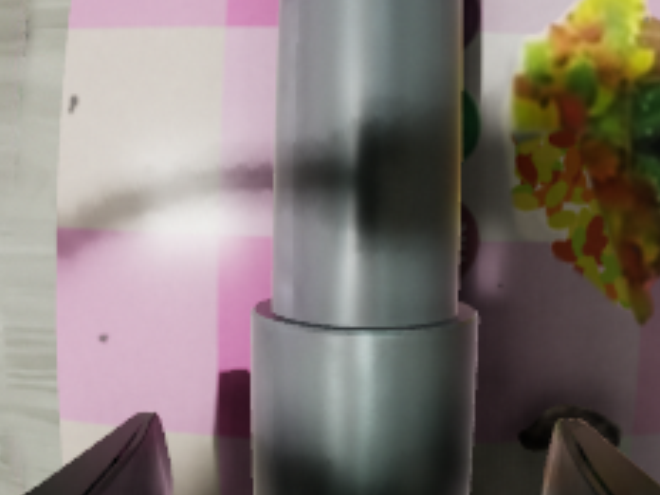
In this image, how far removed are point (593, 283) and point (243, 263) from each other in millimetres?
60

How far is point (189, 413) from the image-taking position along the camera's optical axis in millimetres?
123

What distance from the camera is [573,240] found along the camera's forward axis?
0.386 ft

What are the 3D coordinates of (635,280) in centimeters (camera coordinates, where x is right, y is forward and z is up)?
(5.3, 11.8, -0.7)

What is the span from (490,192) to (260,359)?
4.9 cm

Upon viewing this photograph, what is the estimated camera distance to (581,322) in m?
0.119

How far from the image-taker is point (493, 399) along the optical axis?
120 mm

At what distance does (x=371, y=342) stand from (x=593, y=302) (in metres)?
0.052

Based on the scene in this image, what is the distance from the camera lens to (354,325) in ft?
0.292

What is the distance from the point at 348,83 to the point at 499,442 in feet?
0.230

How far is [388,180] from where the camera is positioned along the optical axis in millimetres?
87

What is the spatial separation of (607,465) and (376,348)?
0.104 feet

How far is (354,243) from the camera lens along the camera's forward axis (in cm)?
8.8

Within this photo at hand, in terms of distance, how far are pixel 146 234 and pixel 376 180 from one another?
2.01 inches

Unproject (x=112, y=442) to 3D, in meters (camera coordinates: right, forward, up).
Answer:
(-0.028, 0.086, -0.025)

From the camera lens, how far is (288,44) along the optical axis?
9.2cm

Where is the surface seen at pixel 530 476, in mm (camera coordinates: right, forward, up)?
(35, 121, -42)

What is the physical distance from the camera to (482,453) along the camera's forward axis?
0.121m
